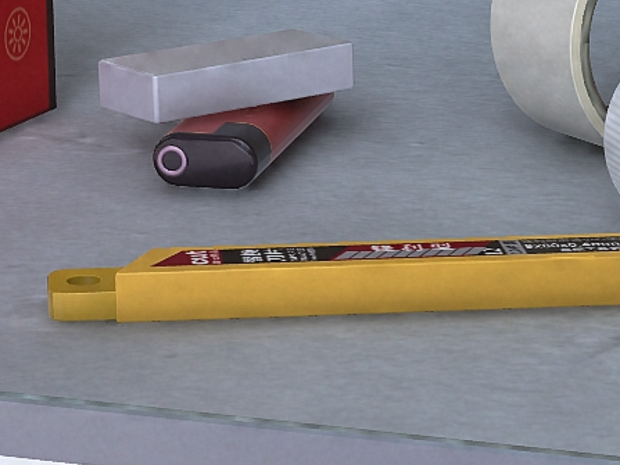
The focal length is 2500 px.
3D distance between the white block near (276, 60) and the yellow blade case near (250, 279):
4.5 in.
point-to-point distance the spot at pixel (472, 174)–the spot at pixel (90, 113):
4.1 in.
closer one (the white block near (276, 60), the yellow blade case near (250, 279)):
The yellow blade case.
